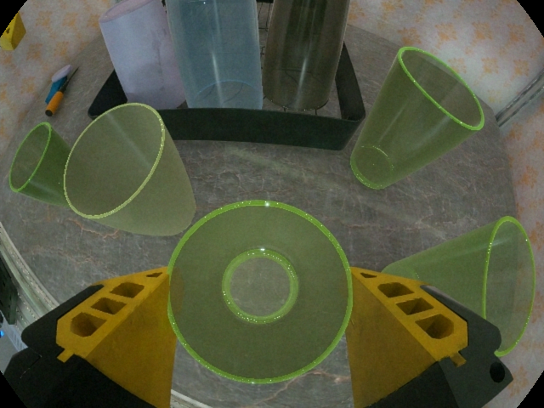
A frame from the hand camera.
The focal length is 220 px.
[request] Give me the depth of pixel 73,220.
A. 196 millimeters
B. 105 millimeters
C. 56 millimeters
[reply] A
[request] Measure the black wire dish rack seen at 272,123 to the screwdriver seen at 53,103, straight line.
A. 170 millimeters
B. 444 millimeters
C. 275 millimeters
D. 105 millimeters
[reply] B
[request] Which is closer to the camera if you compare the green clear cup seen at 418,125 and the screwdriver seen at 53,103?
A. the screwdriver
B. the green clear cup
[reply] B
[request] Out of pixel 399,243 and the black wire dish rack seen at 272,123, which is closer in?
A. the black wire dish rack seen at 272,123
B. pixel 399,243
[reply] A
